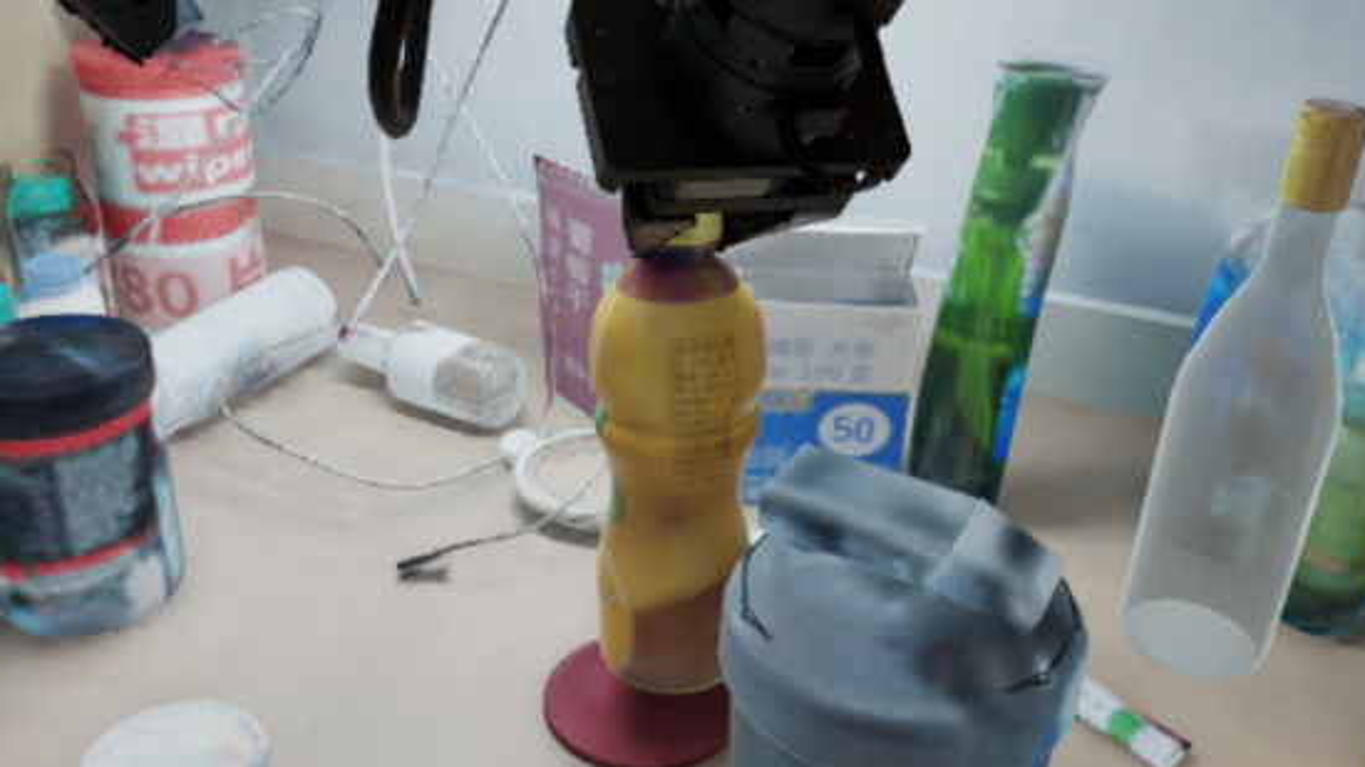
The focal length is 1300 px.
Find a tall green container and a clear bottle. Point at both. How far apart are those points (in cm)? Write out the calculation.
Tall green container: pixel (1021, 197), depth ≈ 66.4 cm
Clear bottle: pixel (1187, 562), depth ≈ 60.0 cm
Gap across the image ≈ 18.9 cm
Depth gap = 66.4 - 60.0 = 6.4 cm
Total distance = sqrt(gap across the image^2 + depth gap^2) = sqrt(18.9^2 + 6.4^2) = 20.0 cm
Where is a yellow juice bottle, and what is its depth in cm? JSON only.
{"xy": [678, 453], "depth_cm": 48.8}
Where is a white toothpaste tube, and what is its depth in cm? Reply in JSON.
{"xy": [1157, 745], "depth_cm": 57.7}
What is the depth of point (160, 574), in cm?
59.8
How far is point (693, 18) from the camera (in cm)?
36.6
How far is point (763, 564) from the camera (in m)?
0.334
